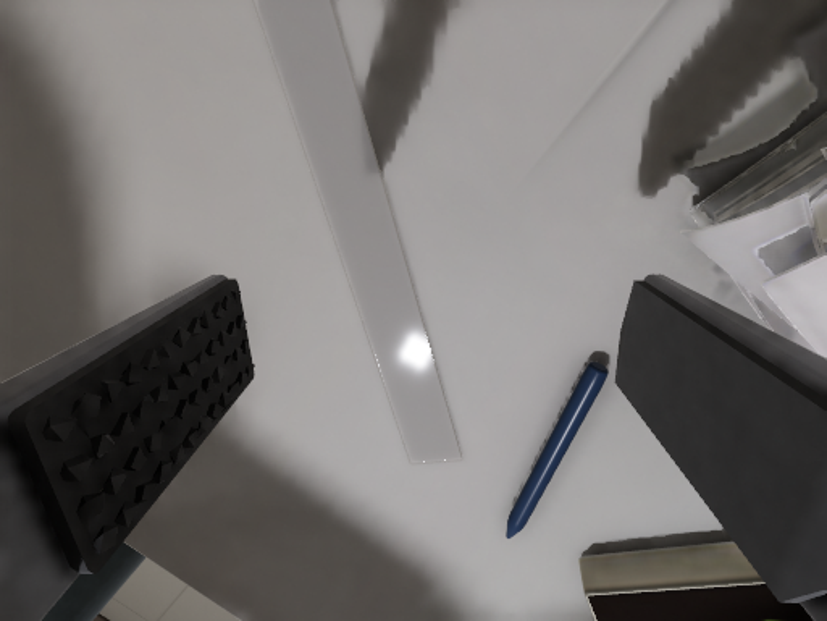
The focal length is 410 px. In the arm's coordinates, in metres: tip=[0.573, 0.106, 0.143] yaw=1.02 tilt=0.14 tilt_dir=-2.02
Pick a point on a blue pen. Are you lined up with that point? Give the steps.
Blue pen: at (572, 421)
Where the gripper would land: (459, 255)
Gap right in the image: about 0.046 m
Gap up in the image: about -0.061 m
Image right, in the arm's axes = (cos(yaw), sin(yaw)) = (cos(1.02), sin(1.02)) = (0.523, 0.852)
Image up, in the arm's axes = (-sin(yaw), cos(yaw)) = (-0.852, 0.523)
Move = gap right * image right + gap up * image up = 0.046 * (0.523, 0.852) + (-0.061) * (-0.852, 0.523) = (0.076, 0.007) m
New position = tip + move = (0.573, 0.106) + (0.076, 0.007) = (0.649, 0.113) m
Length of the move = sqrt(0.076^2 + 0.007^2) = 0.076 m
Lined up (within 0.02 m)? 0.076 >= 0.02, so no
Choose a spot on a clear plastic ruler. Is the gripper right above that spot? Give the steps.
Clear plastic ruler: at (309, 68)
Where the gripper would land: (459, 255)
Gap right in the image: about -0.051 m
Gap up in the image: about 0.062 m
Image right, in the arm's axes = (cos(yaw), sin(yaw)) = (cos(1.02), sin(1.02)) = (0.523, 0.852)
Image up, in the arm's axes = (-sin(yaw), cos(yaw)) = (-0.852, 0.523)
Move = gap right * image right + gap up * image up = -0.051 * (0.523, 0.852) + 0.062 * (-0.852, 0.523) = (-0.079, -0.011) m
New position = tip + move = (0.573, 0.106) + (-0.079, -0.011) = (0.494, 0.095) m
Length of the move = sqrt((-0.079)^2 + (-0.011)^2) = 0.080 m
Lined up (within 0.02 m)? 0.080 >= 0.02, so no
